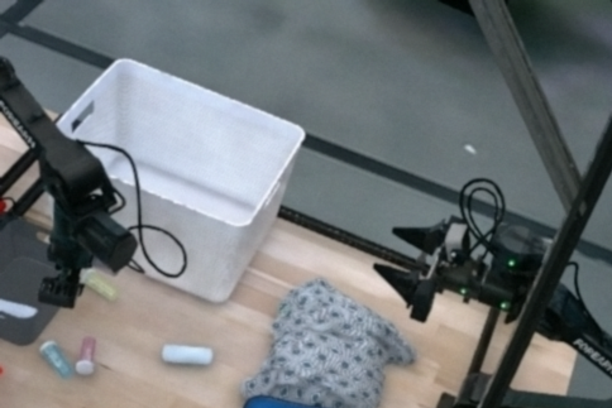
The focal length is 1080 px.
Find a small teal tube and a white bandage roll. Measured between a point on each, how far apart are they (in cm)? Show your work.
Small teal tube: pixel (66, 369), depth ≈ 170.6 cm
White bandage roll: pixel (175, 356), depth ≈ 177.9 cm
Difference across the image ≈ 15.7 cm
Depth difference = 177.9 − 170.6 = 7.3 cm
Distance = √(difference across the image² + depth difference²) = √(15.7² + 7.3²) = 17.3 cm
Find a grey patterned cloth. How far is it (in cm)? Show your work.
Position in the image: (352, 358)
Edges: (273, 330), (381, 400)
Size in pixels = √((381 − 273)² + (400 − 330)²) = 129 px
Real size ≈ 22.1 cm
Distance = focal length × real size ÷ size in pixels = 1080 × 22.1 ÷ 129 = 185.0 cm
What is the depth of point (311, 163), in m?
3.504
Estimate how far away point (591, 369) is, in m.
3.193
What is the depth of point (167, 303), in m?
1.875
